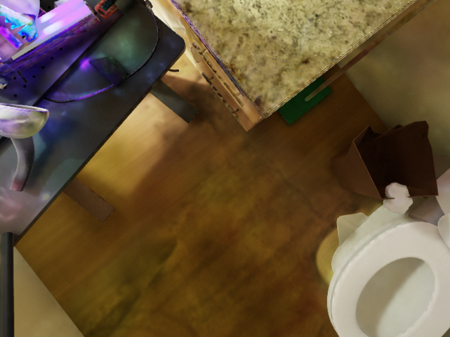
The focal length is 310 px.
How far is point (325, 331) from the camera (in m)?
1.34
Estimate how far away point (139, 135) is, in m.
1.34
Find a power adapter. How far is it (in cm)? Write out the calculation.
Location: (116, 76)
Edge pixels: (98, 58), (122, 80)
Apparent size = √((122 − 98)² + (80 − 58)²) = 33 px
Physical size ≈ 6.6 cm
Depth = focal length × physical size ÷ apparent size = 310 × 6.6 ÷ 33 = 62.0 cm
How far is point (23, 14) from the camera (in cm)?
54.0
